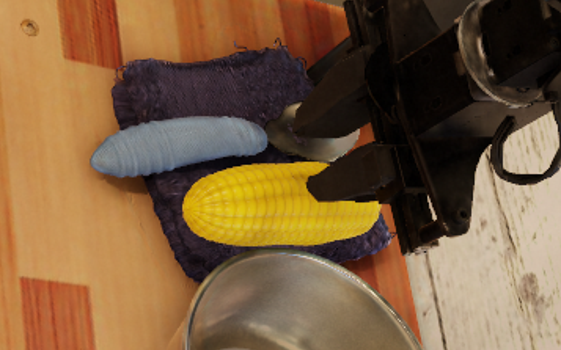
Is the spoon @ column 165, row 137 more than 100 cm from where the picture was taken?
No
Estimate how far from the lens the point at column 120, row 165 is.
75.8 cm
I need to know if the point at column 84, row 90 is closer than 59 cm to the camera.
No
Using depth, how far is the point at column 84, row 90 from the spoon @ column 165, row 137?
4.2 cm
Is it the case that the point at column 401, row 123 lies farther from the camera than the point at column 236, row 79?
No
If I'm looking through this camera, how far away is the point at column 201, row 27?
83.8 cm
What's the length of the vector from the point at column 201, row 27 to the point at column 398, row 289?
14.7 cm
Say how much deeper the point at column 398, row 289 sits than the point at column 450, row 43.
20.2 cm
